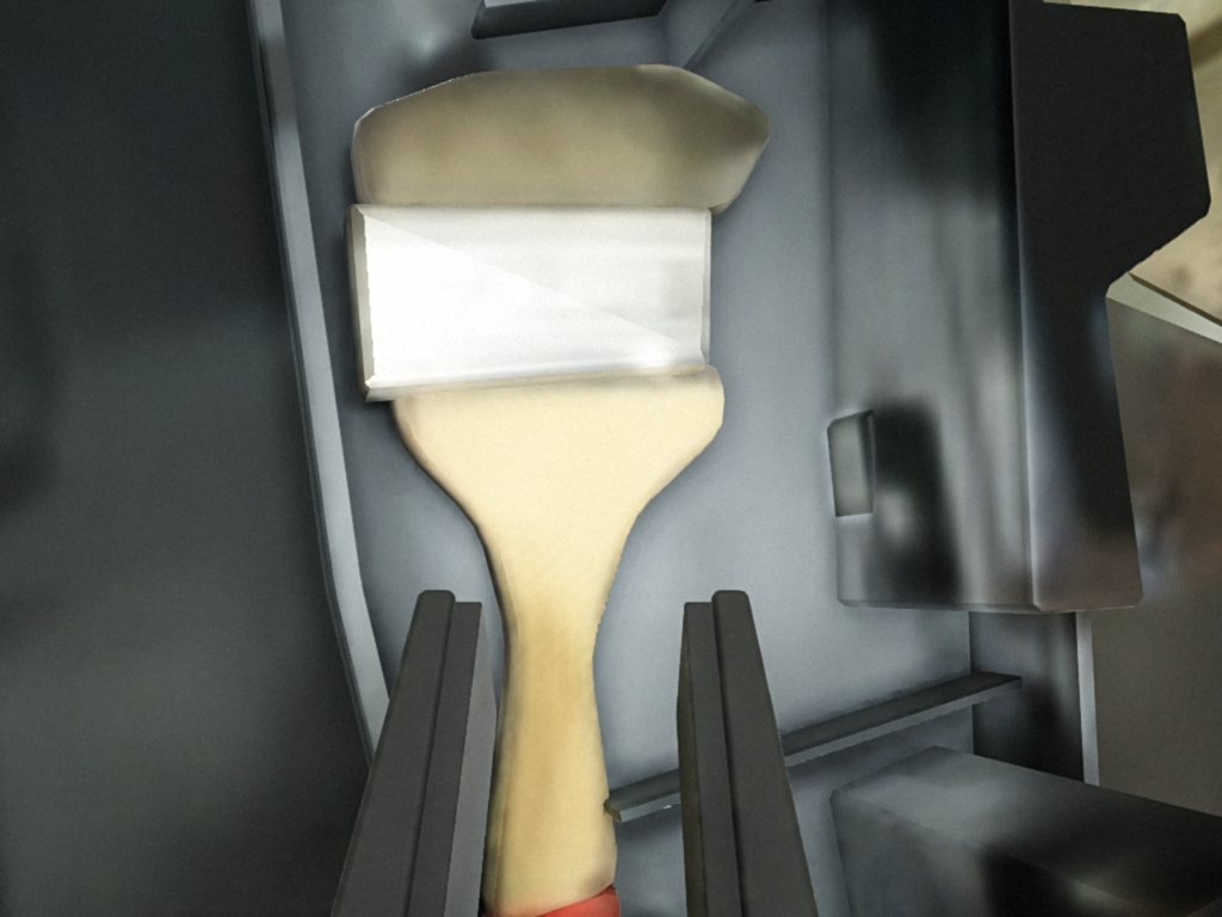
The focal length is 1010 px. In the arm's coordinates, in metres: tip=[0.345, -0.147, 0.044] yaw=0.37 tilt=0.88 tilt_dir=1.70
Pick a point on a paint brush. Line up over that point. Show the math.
Paint brush: at (537, 210)
Where the gripper would land: (498, 632)
Offset right in the picture ~ 0.003 m
Offset up in the picture ~ 0.071 m
Picture right, in the arm's axes = (cos(yaw), sin(yaw)) = (cos(0.37), sin(0.37)) = (0.932, 0.362)
Picture up, in the arm's axes = (-sin(yaw), cos(yaw)) = (-0.362, 0.932)
Move = offset right * picture right + offset up * picture up = 0.003 * (0.932, 0.362) + 0.071 * (-0.362, 0.932) = (-0.023, 0.067) m
New position = tip + move = (0.345, -0.147) + (-0.023, 0.067) = (0.322, -0.080) m
Distance to move = sqrt((-0.023)**2 + 0.067**2) = 0.071 m
Lined up to begin with (within 0.02 m)? 0.071 >= 0.02, so no
